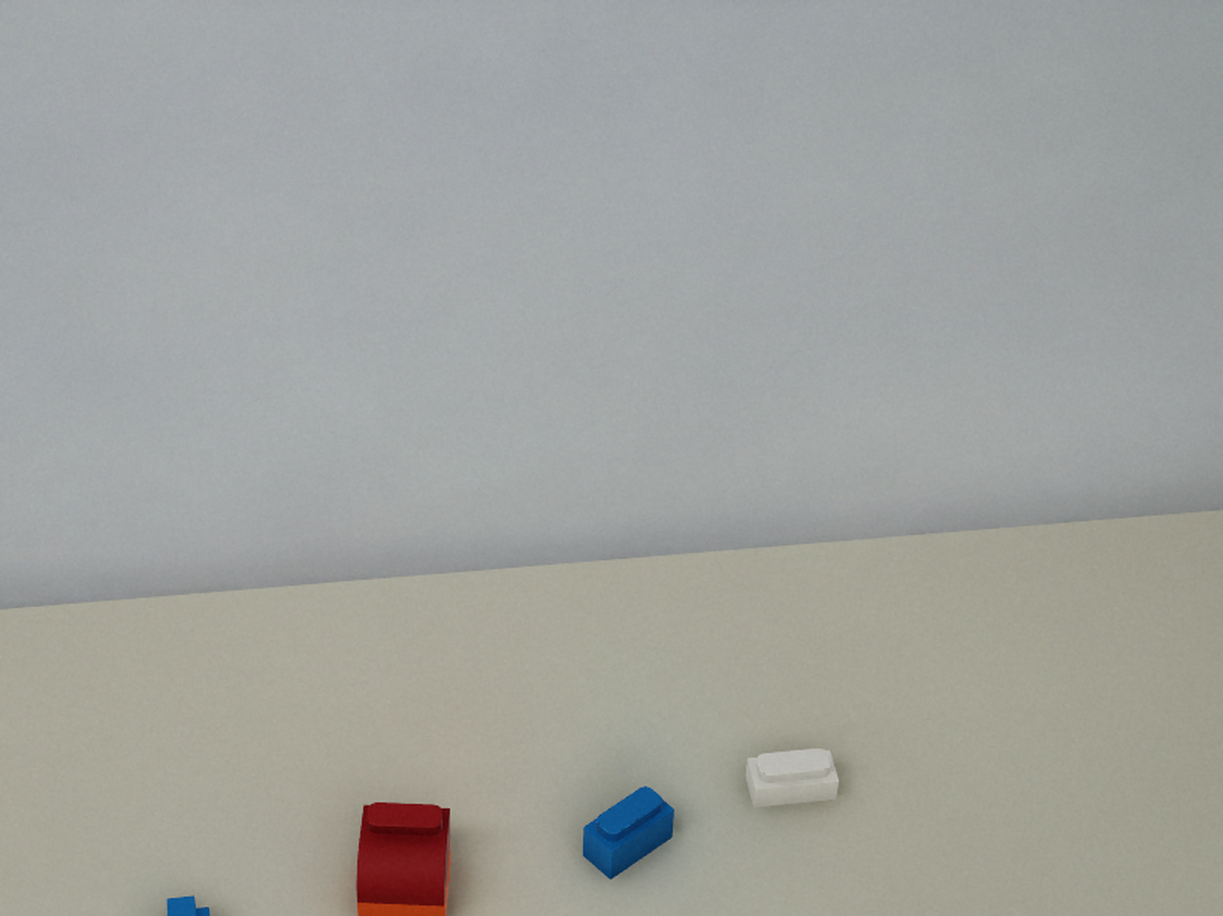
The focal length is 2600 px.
The camera sees the white block at [788, 779] at a depth of 958 mm.
From the blue block at [610, 830] to the white block at [788, 779] it is 75 mm.
Tip to tip, the blue block at [610, 830] measures about 35 mm.
